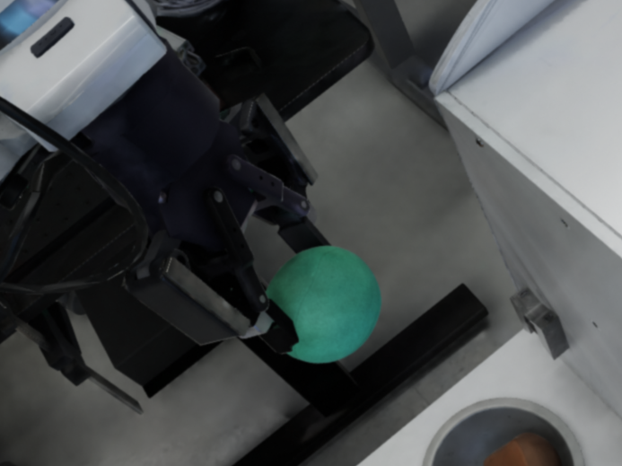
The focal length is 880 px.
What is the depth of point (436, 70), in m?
0.608
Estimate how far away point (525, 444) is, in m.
0.865
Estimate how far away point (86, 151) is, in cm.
40.9
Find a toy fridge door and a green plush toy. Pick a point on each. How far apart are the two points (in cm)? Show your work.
Toy fridge door: pixel (486, 28), depth ≈ 59.9 cm
Green plush toy: pixel (324, 320), depth ≈ 48.1 cm
Difference in the image plane ≈ 22.2 cm
Depth difference = 59.9 - 48.1 = 11.8 cm
Distance = √(difference in the image plane² + depth difference²) = √(22.2² + 11.8²) = 25.1 cm
